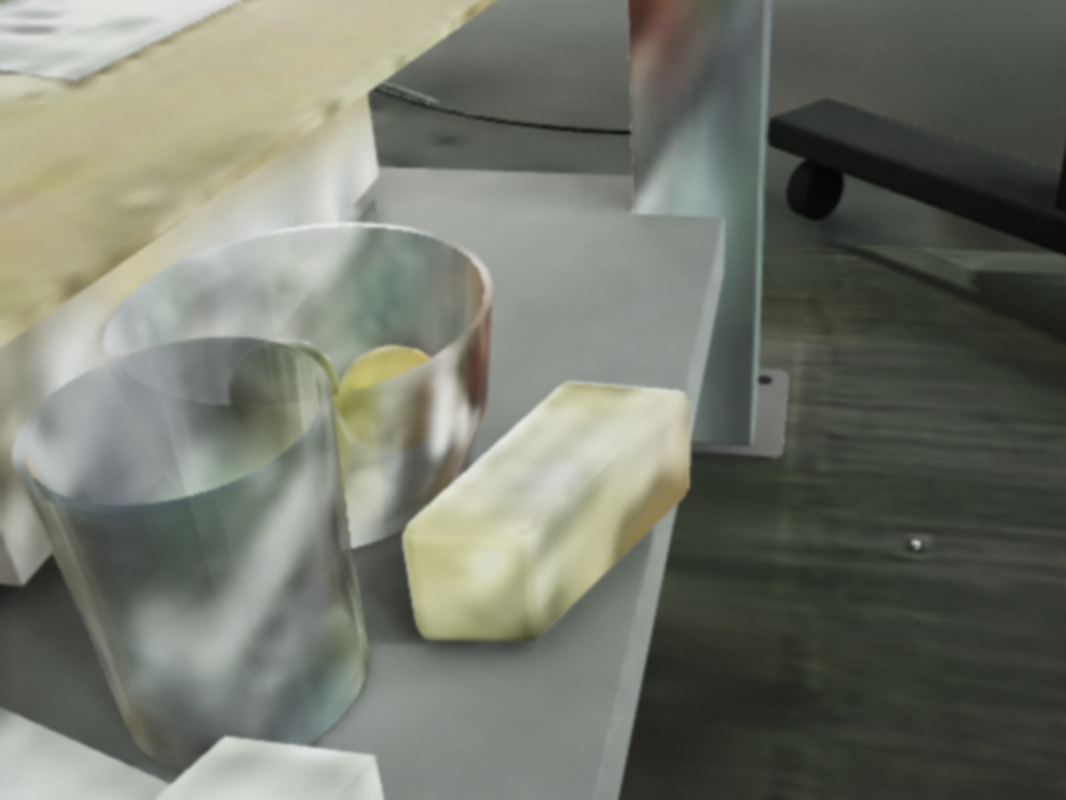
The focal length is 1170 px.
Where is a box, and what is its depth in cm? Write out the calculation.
Position in the image: (569, 446)
Edge pixels: (418, 630), (681, 391)
Size in the image = √((681 − 418)² + (630 − 391)²) = 355 px
Real size ≈ 11.5 cm
Depth = focal length × real size ÷ size in the image = 1170 × 11.5 ÷ 355 = 37.9 cm
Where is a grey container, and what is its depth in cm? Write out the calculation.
Position in the image: (172, 551)
Edge pixels: (65, 579), (348, 521)
Size in the image = √((348 − 65)² + (579 − 521)²) = 289 px
Real size ≈ 7.1 cm
Depth = focal length × real size ÷ size in the image = 1170 × 7.1 ÷ 289 = 28.7 cm
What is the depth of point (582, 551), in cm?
36.4
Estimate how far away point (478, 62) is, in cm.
136.6
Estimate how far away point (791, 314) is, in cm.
83.4
